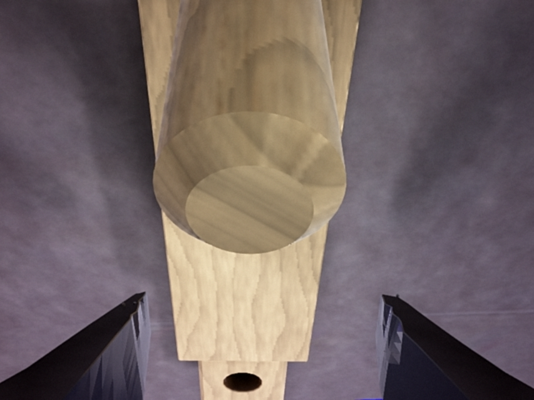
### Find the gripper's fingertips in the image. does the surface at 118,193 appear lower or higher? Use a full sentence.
The surface at 118,193 is higher in the image.

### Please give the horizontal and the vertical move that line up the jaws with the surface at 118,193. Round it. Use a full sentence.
To aim the arm at the surface at 118,193, jog it 3 cm to the left and 2 cm up.

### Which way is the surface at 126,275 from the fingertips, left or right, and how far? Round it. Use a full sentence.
The horizontal offset in the image from the tool tip to the surface at 126,275 is 3 cm to the left.

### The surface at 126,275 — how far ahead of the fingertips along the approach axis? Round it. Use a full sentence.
The forward offset of the surface at 126,275 from the gripper's fingertips along the approach axis is 2 cm.

